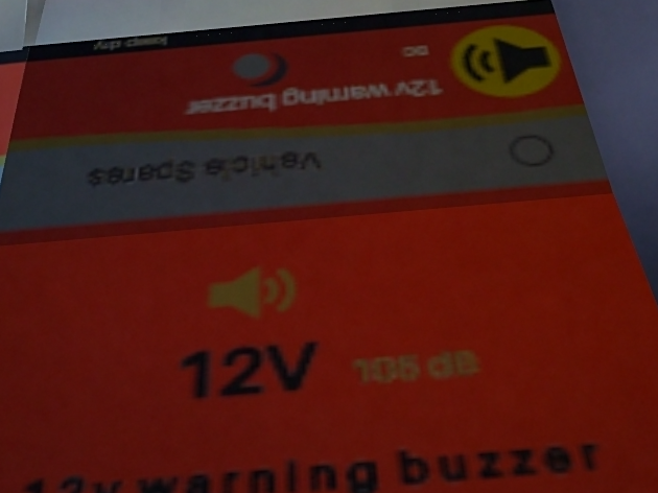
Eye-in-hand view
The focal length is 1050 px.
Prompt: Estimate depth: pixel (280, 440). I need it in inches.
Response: about 4 in

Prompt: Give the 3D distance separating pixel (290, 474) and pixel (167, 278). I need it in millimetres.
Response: about 34 mm

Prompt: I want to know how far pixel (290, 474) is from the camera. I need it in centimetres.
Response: about 10 cm

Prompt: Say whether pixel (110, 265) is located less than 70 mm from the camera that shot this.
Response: no

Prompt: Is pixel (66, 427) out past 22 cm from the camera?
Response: no

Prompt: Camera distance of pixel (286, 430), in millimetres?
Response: about 107 mm

